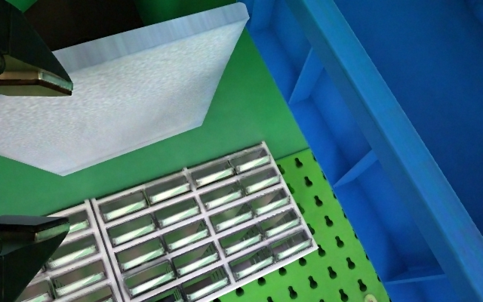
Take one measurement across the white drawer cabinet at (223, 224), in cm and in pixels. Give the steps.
True size ≈ 33.1 cm
Edges: (110, 263), (294, 201)
Apparent size = sqrt((294 - 110)^2 + (263 - 201)^2) = 194 px
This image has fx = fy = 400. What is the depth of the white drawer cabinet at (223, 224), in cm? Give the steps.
Distance = focal length * true size / apparent size = 400 * 33.1 / 194 = 68.2 cm
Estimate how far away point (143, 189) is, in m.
0.687
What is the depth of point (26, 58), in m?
0.126
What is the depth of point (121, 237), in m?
0.639
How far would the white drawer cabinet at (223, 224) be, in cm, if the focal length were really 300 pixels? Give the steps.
Distance = focal length * true size / apparent size = 300 * 33.1 / 194 = 51.2 cm
